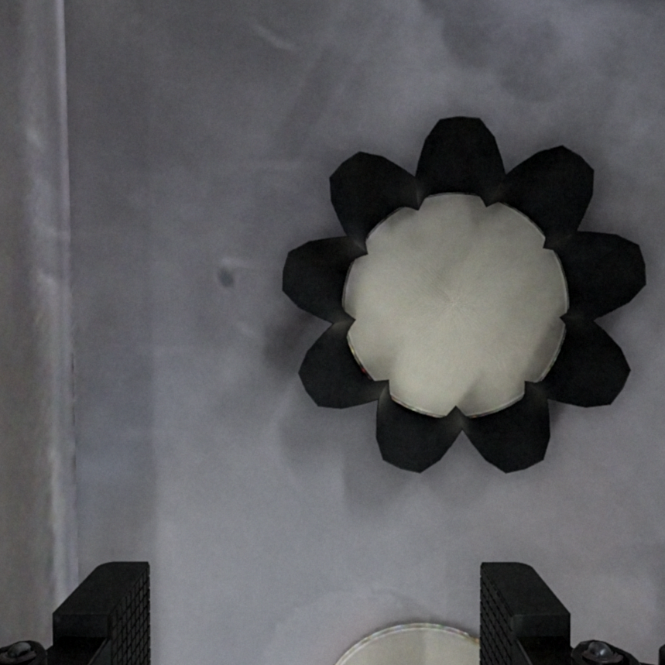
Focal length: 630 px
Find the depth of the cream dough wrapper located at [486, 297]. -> 128 mm
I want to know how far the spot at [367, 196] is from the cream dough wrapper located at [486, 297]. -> 32 mm
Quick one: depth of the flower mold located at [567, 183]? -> 120 mm
